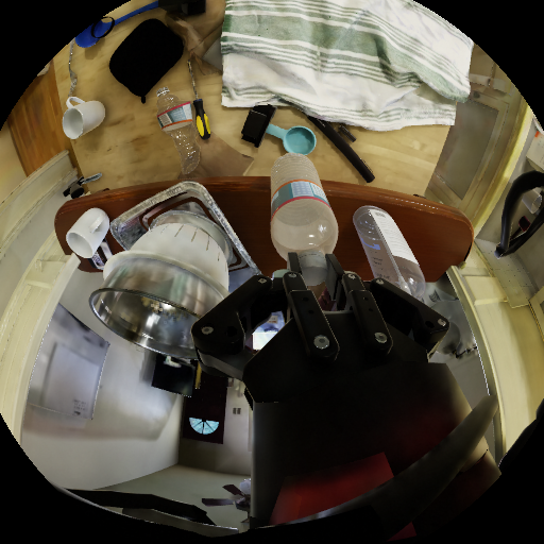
closest between the foil tray @ (129, 225) and the spot at pixel (425, 376): The spot at pixel (425, 376).
the clear water bottle @ (301, 213) depth value: 16.6 centimeters.
the black pot holder @ (137, 74) to the spot at pixel (264, 231) straight line: 48.3 centimeters.
the white colander @ (182, 251) to the spot at pixel (437, 231) dist: 55.7 centimeters.
straight-line distance the clear pump bottle @ (386, 247) to the clear water bottle @ (301, 213): 19.8 centimeters.
the white colander @ (182, 251) z-depth: 29.8 centimeters.
